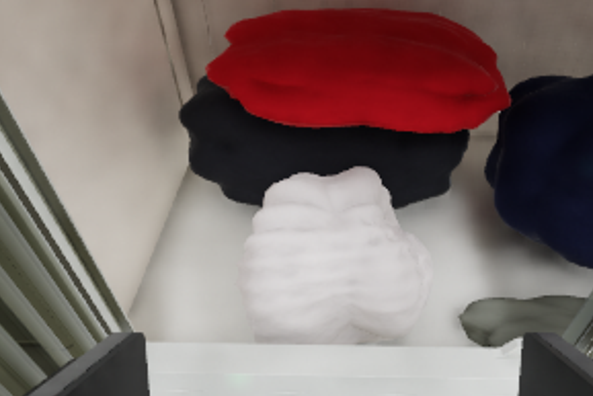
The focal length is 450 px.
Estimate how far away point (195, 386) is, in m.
0.223
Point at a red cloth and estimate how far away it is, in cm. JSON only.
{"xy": [403, 91], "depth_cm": 24.6}
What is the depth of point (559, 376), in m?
0.087
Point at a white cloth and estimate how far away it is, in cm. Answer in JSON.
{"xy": [294, 263], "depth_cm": 21.2}
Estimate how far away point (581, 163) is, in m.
0.244
